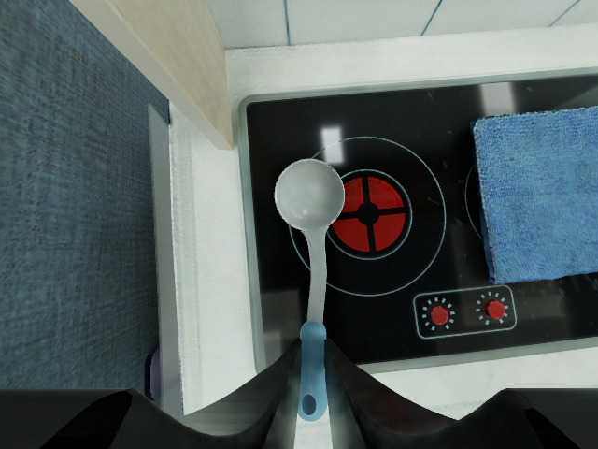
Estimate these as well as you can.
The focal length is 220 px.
Question: nearer the camera? the blue cloth located at [570, 212] or the spot at [92, 250]
Answer: The blue cloth located at [570, 212]

Question: What is the depth value of the spot at [491, 81]?
Answer: 144 millimeters

Question: How far into the scene is the spot at [389, 316], counting from the camera?
Answer: 137 millimeters

